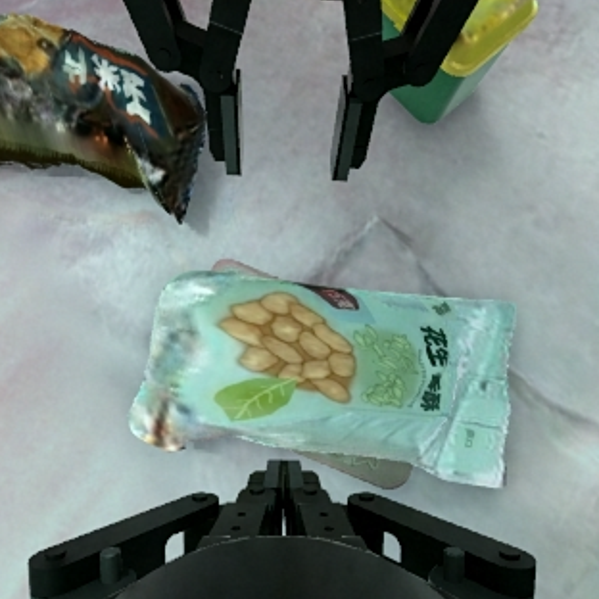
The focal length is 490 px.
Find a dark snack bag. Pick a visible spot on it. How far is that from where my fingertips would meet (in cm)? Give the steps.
Where the fingertips would meet: pixel (283, 488), depth ≈ 20.2 cm
Dark snack bag: pixel (52, 96), depth ≈ 30.1 cm
Ahead = object depth - fingertip depth = 30.1 - 20.2 = 9.9 cm
Right of the fingertips ≈ -14.2 cm
Down from the fingertips ≈ -21.5 cm
Total distance = √(ahead² + right² + down²) = √(9.9² + (-14.2)² + (-21.5)²) = 27.6 cm
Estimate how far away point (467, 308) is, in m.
0.303
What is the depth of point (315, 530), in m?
0.124
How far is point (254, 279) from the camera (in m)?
0.288
